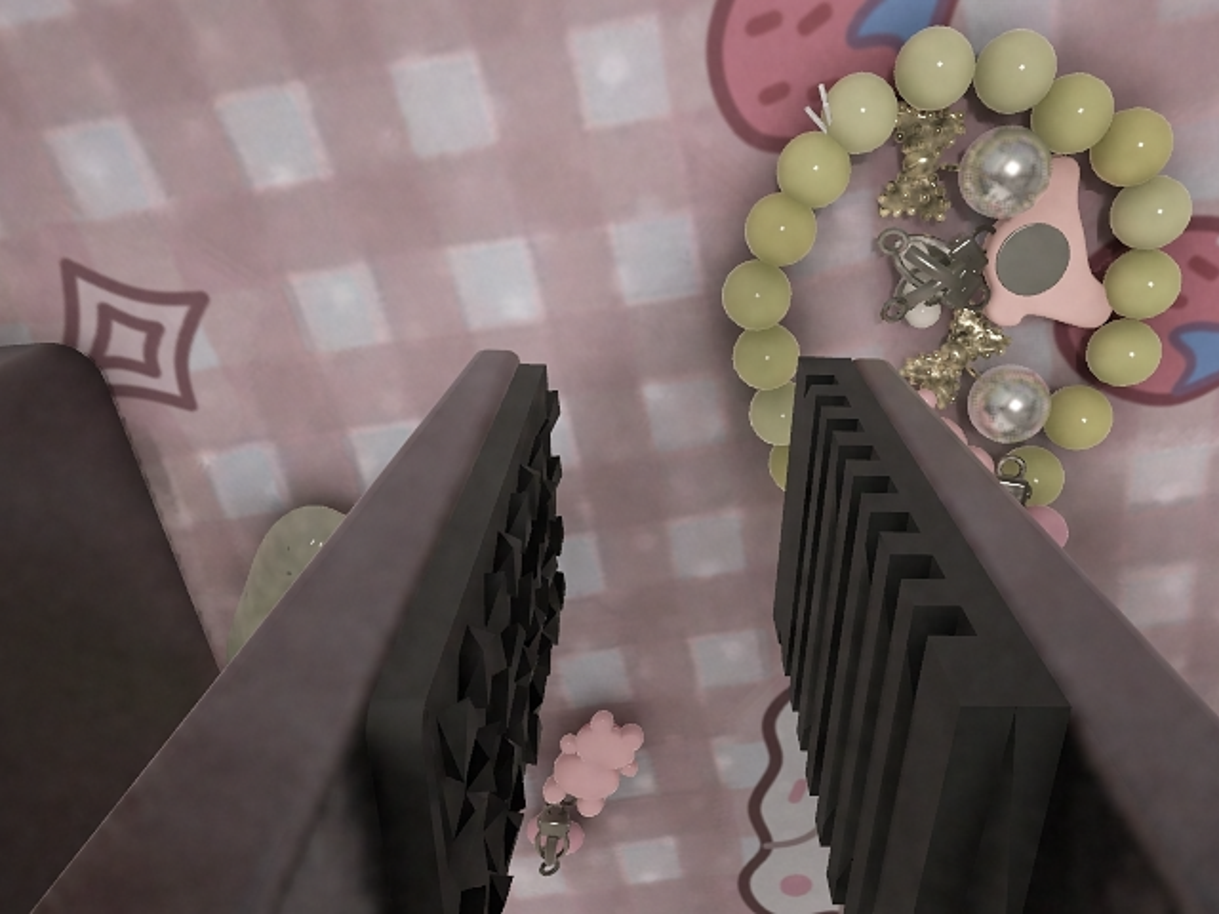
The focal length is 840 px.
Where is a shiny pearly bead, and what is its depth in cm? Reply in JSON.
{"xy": [1002, 170], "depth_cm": 10.6}
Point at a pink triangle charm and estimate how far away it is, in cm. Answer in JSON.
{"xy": [1037, 275], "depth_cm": 11.7}
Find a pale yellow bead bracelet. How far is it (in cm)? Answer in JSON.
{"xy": [1141, 221], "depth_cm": 11.1}
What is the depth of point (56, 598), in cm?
11.6
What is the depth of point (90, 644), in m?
0.121
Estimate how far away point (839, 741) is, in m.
0.049
